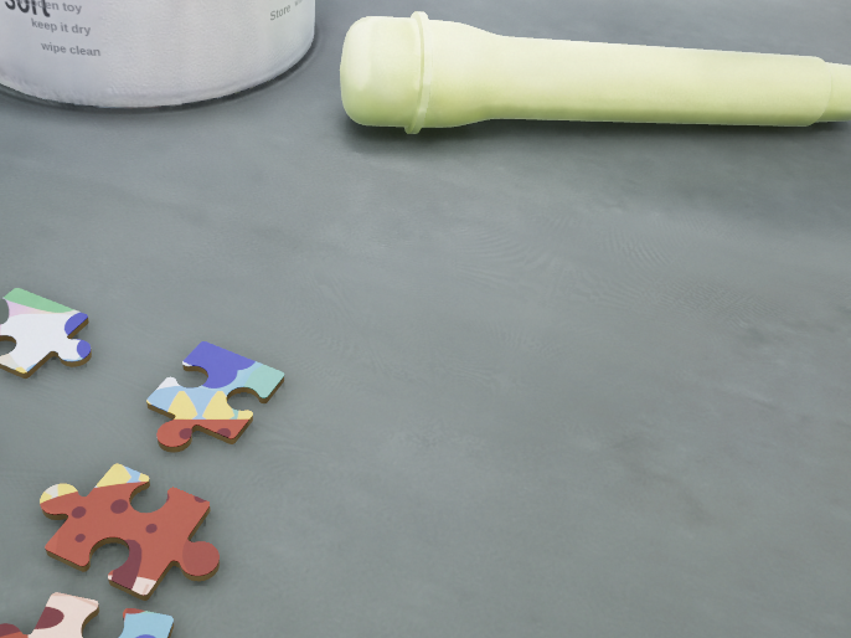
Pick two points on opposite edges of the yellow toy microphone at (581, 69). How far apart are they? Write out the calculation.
Physical size ≈ 22.1 cm
Edges: (340, 74), (839, 64)
Apparent size = sqrt((839 - 340)^2 + (74 - 64)^2) = 499 px
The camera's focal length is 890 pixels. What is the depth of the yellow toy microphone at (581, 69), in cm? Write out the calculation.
Distance from the camera = focal length * physical size / apparent size = 890 * 22.1 / 499 = 39.4 cm
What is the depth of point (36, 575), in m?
0.215
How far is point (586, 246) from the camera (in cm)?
33.0
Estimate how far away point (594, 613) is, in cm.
21.3
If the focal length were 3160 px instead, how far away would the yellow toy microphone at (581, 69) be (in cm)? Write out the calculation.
Distance from the camera = focal length * physical size / apparent size = 3160 * 22.1 / 499 = 140.0 cm
